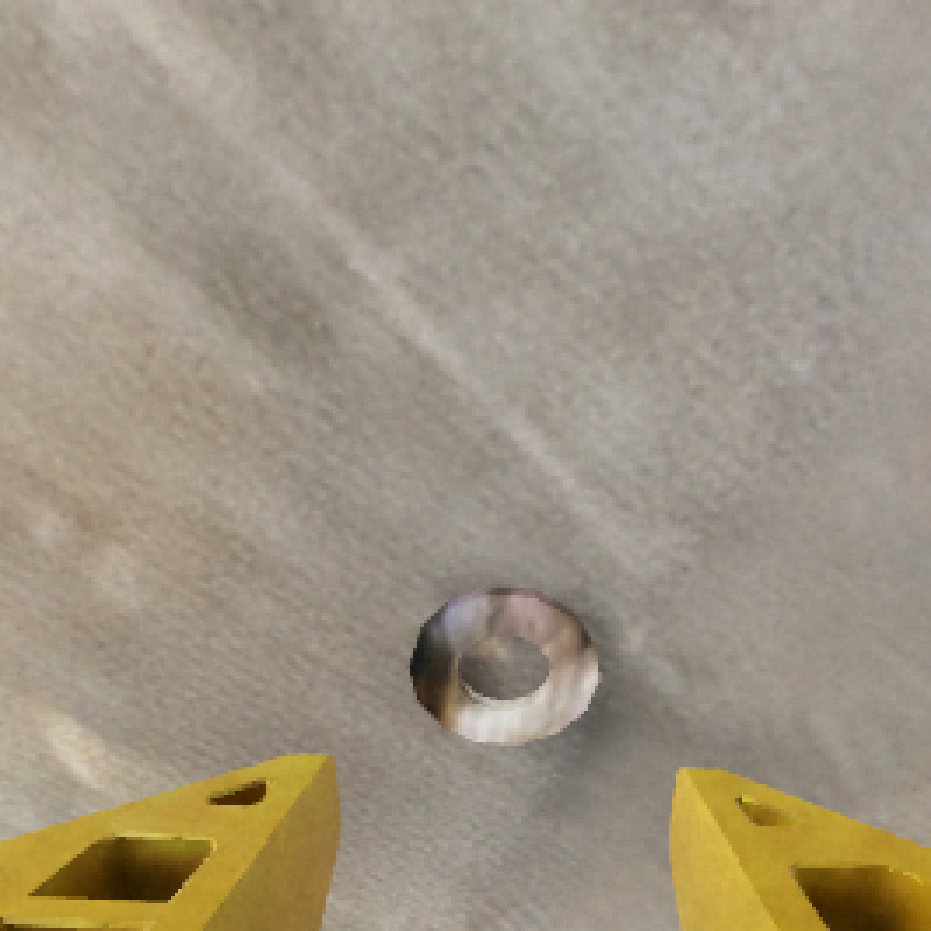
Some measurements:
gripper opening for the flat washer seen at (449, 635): 0.026 meters
